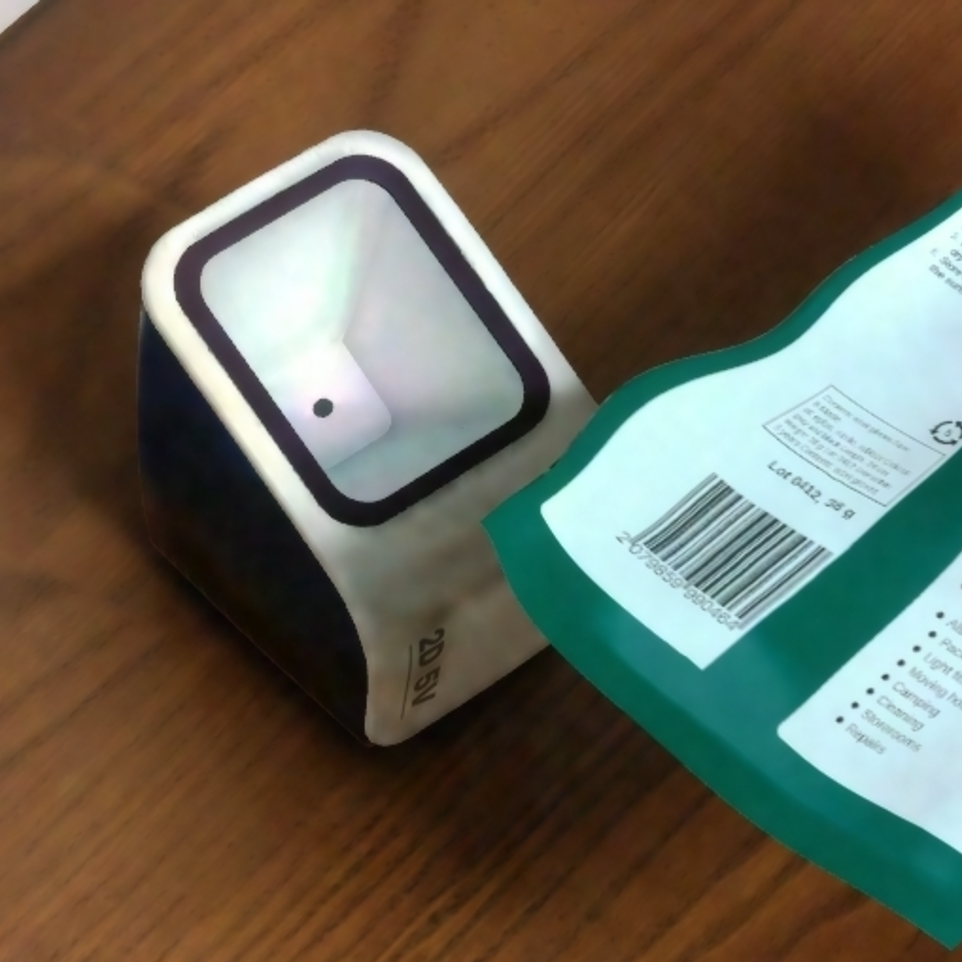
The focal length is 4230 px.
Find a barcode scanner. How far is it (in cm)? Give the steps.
Location: (261, 320)
Edge pixels: (194, 215), (511, 670)
Size in the image = sqrt((511 - 194)^2 + (670 - 215)^2) = 555 px
Physical size: about 14.0 cm
Distance = focal length * physical size / size in the image = 4230 * 14.0 / 555 = 106.7 cm
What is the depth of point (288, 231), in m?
1.04
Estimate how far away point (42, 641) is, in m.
1.06
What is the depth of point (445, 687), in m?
1.05
